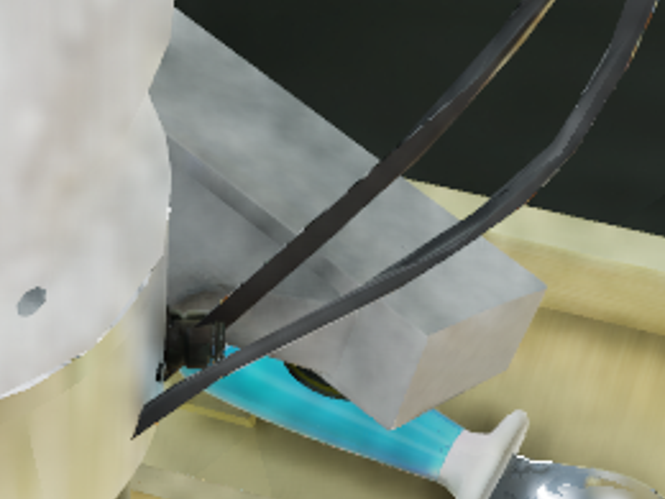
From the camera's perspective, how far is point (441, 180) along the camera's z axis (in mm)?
1315

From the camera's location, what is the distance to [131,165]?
38.7 cm

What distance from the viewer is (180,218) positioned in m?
0.468

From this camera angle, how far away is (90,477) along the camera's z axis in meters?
0.416

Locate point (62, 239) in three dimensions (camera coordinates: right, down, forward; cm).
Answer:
(-3.8, -0.1, 37.6)

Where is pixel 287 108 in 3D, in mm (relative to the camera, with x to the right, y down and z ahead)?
(-8, -26, 499)

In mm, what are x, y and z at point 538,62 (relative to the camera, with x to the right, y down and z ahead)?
(104, -95, 1343)

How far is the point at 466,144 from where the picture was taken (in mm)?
1323

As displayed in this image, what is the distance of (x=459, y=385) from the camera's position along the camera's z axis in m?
0.473

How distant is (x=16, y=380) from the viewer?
384mm

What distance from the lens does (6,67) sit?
336 millimetres

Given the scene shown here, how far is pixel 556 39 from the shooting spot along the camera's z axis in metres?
1.349
